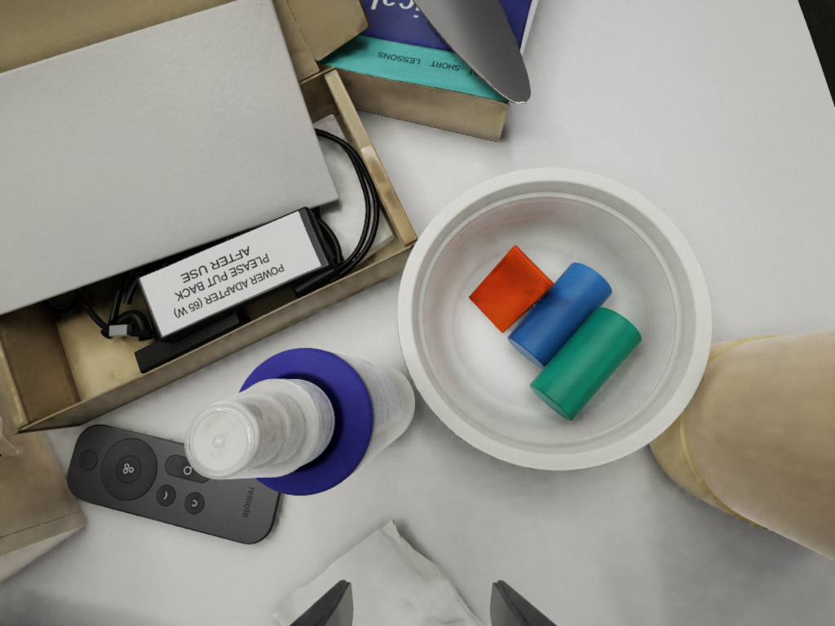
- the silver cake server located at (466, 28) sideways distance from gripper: right: 28 mm
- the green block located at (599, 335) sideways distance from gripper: right: 97 mm
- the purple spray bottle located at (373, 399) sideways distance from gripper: left: 17 mm
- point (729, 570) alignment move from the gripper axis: right: 176 mm; down: 134 mm
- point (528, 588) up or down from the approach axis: down
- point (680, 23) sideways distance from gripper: right: 178 mm
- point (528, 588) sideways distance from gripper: right: 64 mm
